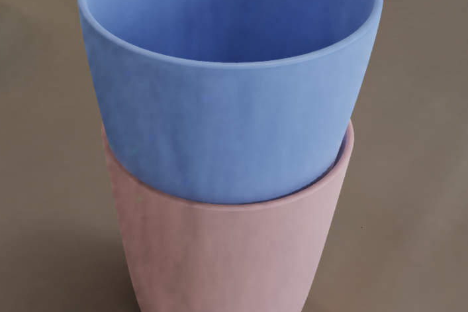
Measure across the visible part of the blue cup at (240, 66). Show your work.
Physical size ≈ 7.2 cm
Endpoints: (88, 66), (367, 66)
Size in the image = 367 - 88 = 279 px
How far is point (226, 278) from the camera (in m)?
0.212
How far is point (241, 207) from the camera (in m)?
0.190
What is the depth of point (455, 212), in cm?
32.3
